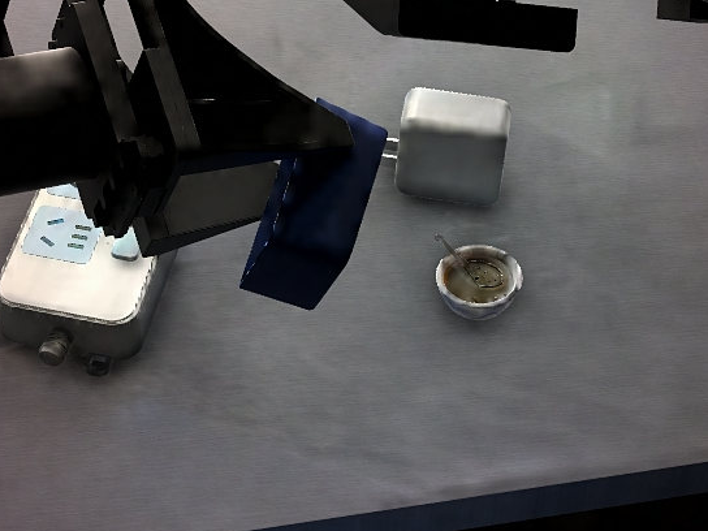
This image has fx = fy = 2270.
depth at the spot at pixel (506, 320) ... 113 cm.
depth to the spot at pixel (65, 320) ... 107 cm.
3D distance between the spot at pixel (245, 519) and the charger at (466, 152) ... 24 cm.
